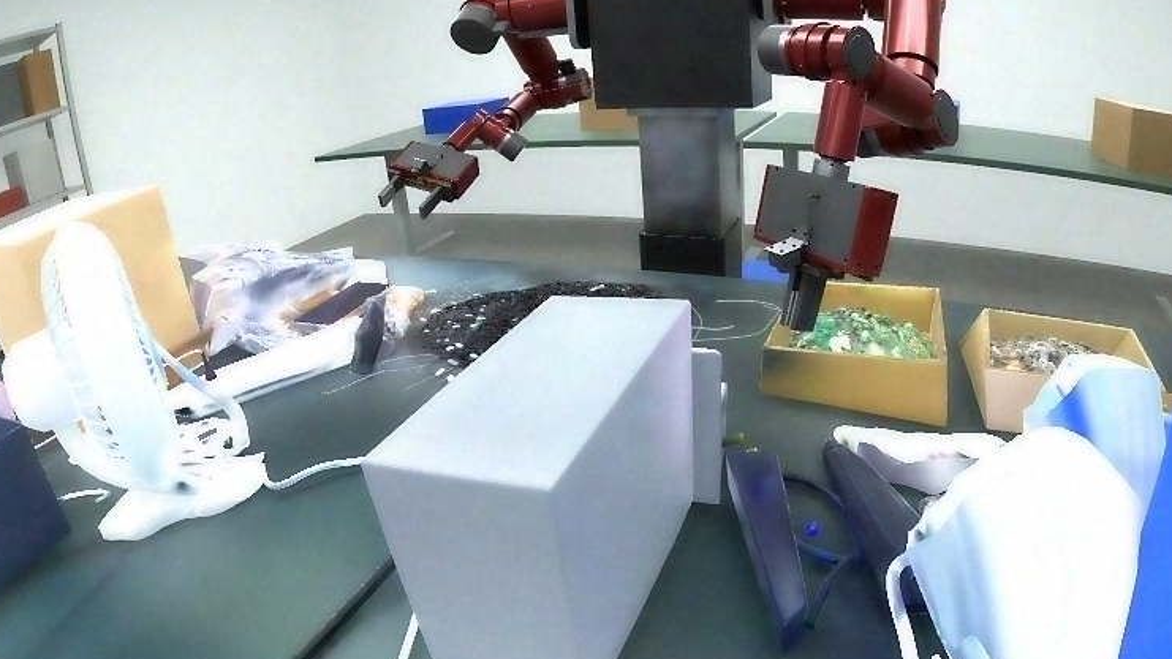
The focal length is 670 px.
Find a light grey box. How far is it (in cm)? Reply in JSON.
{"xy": [472, 498], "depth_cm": 31.9}
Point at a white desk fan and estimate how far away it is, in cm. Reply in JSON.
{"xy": [54, 364], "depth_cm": 46.8}
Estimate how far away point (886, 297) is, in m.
0.819
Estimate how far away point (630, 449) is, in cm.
39.7
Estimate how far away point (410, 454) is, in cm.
33.5
